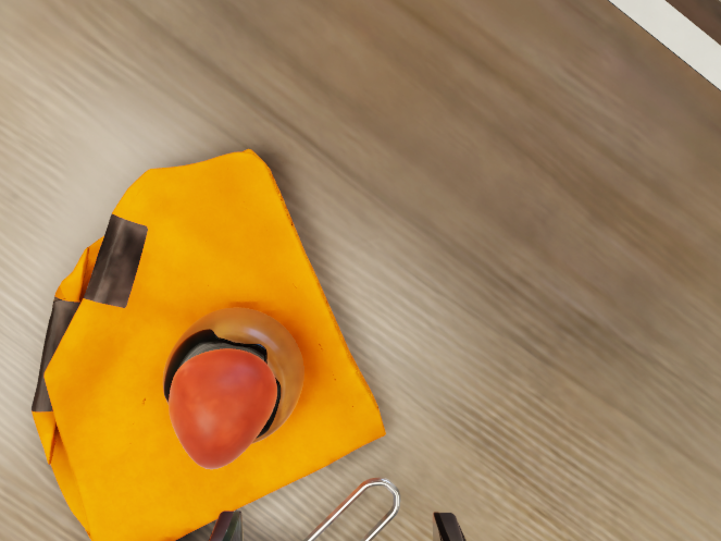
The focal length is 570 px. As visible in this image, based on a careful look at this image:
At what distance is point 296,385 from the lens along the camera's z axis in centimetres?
25.8

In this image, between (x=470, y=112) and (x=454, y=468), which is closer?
(x=470, y=112)

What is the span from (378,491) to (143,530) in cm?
11.5

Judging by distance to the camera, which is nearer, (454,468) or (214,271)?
(214,271)

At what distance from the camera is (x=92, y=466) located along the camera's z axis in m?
0.277

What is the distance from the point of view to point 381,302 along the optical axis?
288mm

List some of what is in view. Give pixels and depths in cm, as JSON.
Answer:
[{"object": "red rounded toy", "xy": [214, 403], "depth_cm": 21.4}]

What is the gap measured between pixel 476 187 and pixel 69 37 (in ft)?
0.691

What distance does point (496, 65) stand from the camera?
0.275 m

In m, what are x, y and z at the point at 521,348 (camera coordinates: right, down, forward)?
(0.081, 0.038, 0.295)

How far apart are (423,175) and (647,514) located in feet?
0.683

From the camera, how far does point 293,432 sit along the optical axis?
0.927 ft

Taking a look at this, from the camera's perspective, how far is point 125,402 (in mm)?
274

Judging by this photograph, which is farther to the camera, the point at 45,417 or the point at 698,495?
the point at 698,495

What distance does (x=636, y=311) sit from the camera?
295mm

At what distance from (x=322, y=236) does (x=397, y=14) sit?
114 mm

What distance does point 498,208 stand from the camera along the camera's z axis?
0.285 m

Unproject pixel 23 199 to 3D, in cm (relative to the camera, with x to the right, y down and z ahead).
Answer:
(-16.4, -3.5, 27.3)
